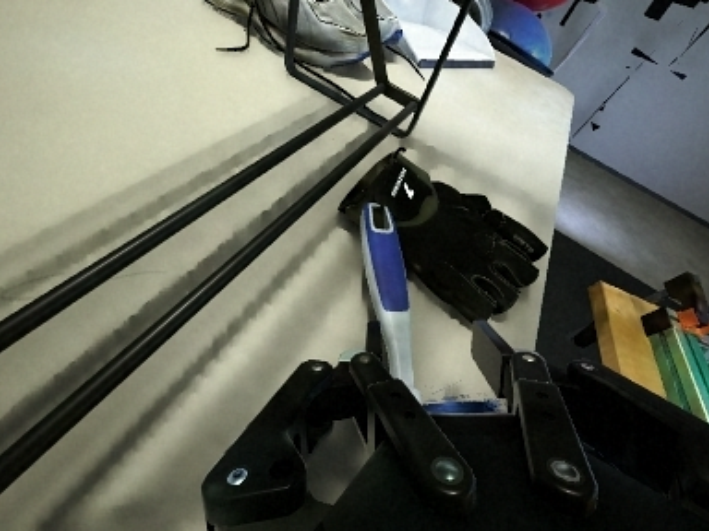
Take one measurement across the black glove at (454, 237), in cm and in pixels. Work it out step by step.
True size: about 17.0 cm
Edges: (373, 165), (518, 294)
Apparent size = sqrt((518 - 373)^2 + (294 - 165)^2) = 194 px
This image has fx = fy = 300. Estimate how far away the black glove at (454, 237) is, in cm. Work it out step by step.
Depth = focal length * true size / apparent size = 300 * 17.0 / 194 = 26.3 cm
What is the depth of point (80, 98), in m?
0.255
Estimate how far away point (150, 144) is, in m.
0.247
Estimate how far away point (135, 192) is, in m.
0.217
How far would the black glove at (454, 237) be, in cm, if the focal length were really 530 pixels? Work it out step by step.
Depth = focal length * true size / apparent size = 530 * 17.0 / 194 = 46.4 cm
